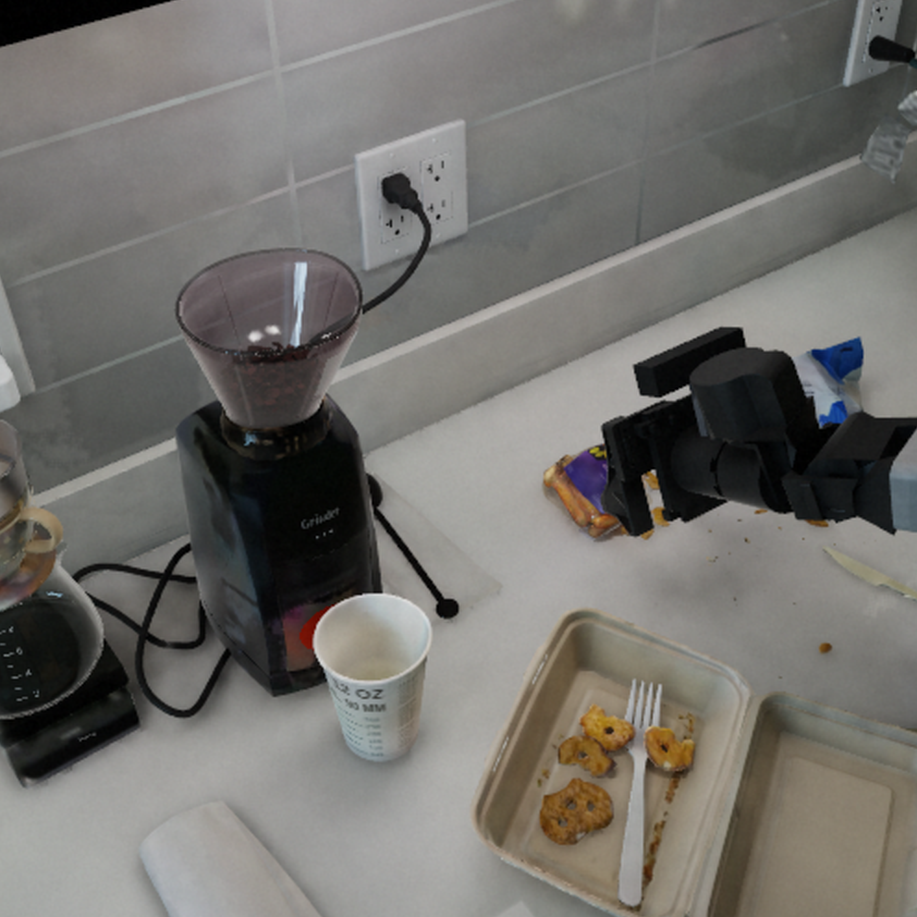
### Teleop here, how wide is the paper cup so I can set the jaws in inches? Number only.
3

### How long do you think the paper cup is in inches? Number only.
5

